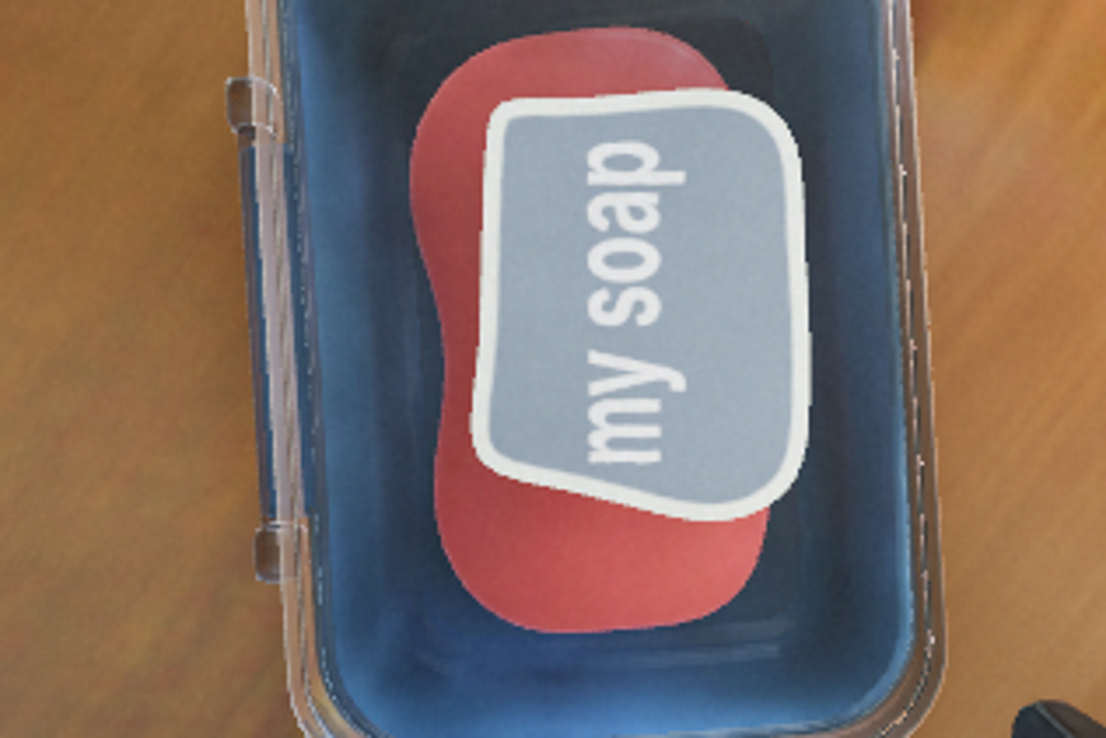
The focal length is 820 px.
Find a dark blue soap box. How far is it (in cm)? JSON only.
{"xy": [519, 113], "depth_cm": 9.5}
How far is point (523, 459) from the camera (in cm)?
9.5
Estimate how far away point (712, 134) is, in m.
0.095
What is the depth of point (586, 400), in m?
0.095
